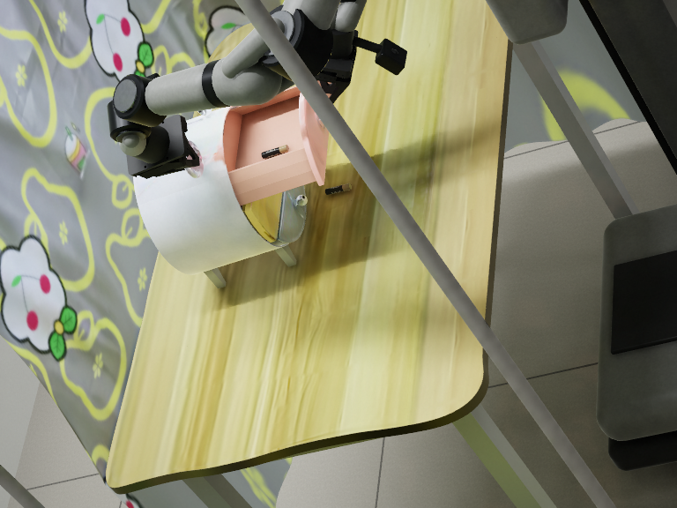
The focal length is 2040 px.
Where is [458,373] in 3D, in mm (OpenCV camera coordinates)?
(169, 168, 2873)

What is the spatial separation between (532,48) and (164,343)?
32.77 inches

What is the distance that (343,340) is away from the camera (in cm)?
302.8

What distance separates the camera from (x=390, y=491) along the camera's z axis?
150.33 inches

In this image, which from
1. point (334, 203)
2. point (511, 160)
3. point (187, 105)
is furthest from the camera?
point (511, 160)

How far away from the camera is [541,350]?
3.86 meters

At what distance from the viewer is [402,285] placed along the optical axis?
9.986 feet

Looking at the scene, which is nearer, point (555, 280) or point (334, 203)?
point (334, 203)

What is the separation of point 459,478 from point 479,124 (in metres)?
0.83

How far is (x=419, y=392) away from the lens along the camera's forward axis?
2887 millimetres

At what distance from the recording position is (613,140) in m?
4.13

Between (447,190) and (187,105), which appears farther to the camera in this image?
(447,190)

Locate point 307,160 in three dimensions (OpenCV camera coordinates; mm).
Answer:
(-46, -137, 3006)

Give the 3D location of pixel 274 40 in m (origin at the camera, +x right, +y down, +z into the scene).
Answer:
(-0.069, -0.231, 2.204)

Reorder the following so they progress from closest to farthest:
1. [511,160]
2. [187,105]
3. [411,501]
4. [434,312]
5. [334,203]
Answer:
[187,105]
[434,312]
[334,203]
[411,501]
[511,160]

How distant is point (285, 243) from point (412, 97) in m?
0.35

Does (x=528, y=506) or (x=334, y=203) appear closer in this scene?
(x=528, y=506)

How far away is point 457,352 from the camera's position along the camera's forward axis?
2901 mm

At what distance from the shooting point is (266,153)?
309.7 cm

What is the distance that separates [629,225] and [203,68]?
1.21m

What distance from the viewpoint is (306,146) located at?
3000mm

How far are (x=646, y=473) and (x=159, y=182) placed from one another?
1.05 meters

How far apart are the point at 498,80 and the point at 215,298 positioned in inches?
22.29
